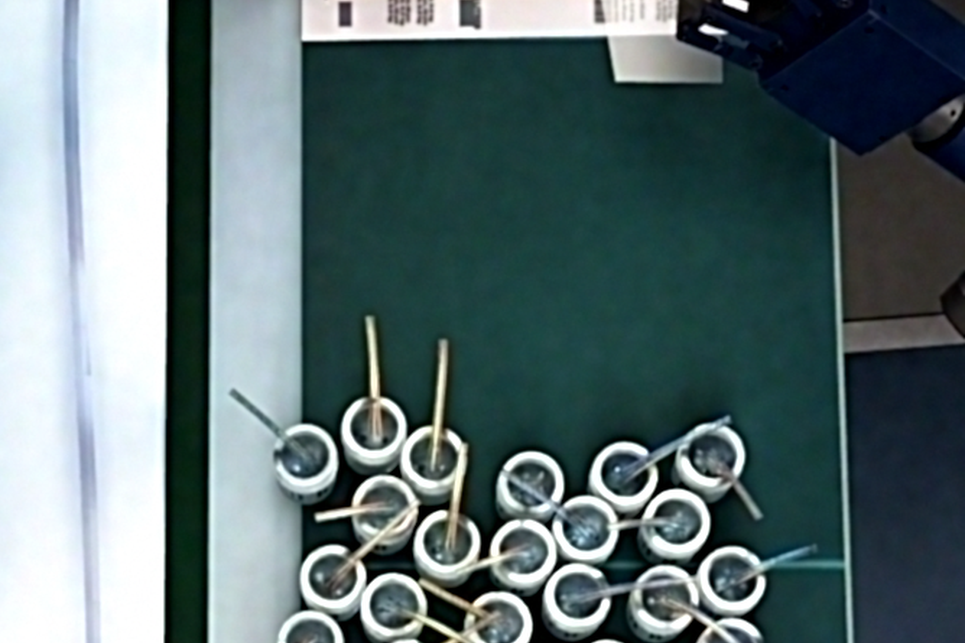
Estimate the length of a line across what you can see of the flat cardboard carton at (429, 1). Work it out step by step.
Actual size: about 17.6 cm
Endpoints: (302, 1), (602, 1)
Size in pixels = 602 - 302 = 300 px
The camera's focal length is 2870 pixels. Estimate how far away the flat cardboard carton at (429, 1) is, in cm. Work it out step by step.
Distance = focal length * actual size / size in pixels = 2870 * 17.6 / 300 = 168.4 cm
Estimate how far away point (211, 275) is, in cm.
166.8
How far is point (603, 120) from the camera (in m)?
1.67
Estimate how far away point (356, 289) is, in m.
1.66
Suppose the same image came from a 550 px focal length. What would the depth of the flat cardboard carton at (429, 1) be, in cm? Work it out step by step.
Distance = focal length * actual size / size in pixels = 550 * 17.6 / 300 = 32.3 cm
